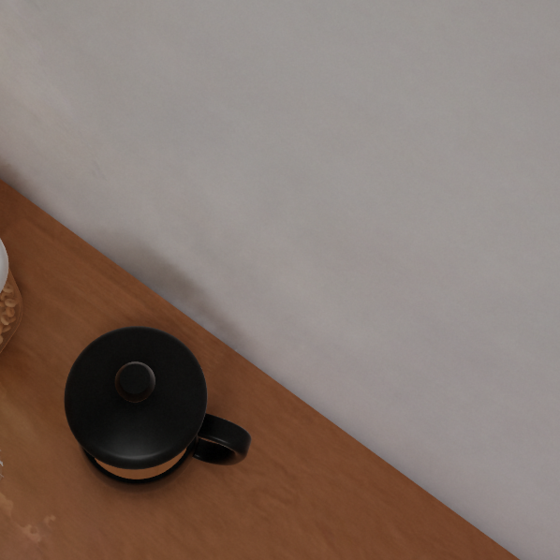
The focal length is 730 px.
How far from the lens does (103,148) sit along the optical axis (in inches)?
20.66

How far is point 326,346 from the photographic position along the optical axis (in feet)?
1.875

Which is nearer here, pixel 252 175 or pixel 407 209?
pixel 407 209

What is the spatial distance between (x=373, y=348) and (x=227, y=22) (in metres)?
0.270

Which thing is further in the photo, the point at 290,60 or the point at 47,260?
the point at 47,260

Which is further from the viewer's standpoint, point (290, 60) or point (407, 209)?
point (407, 209)

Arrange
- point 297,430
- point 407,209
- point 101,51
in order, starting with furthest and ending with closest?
point 297,430 > point 101,51 > point 407,209

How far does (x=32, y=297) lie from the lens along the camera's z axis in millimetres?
710

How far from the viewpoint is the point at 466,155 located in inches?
12.22

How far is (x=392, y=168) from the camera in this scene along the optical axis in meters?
0.346

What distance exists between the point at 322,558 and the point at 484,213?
44.2cm

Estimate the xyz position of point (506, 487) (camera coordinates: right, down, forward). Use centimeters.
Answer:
(17.0, 15.7, 58.1)

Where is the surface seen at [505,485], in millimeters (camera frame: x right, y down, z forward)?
(169, 155, 579)

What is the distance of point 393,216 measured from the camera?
1.238 feet

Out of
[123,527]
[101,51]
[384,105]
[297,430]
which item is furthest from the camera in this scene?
[297,430]

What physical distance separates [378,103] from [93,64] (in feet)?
0.666

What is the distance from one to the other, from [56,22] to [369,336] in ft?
0.939

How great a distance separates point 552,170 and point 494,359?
0.168 metres

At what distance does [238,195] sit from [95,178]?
177 mm

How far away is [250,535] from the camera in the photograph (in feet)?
2.194

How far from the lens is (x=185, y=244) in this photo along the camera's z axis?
1.901 ft

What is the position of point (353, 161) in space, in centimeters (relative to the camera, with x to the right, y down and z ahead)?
(3.5, -5.8, 35.9)

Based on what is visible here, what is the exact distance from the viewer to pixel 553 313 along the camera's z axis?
36.4cm
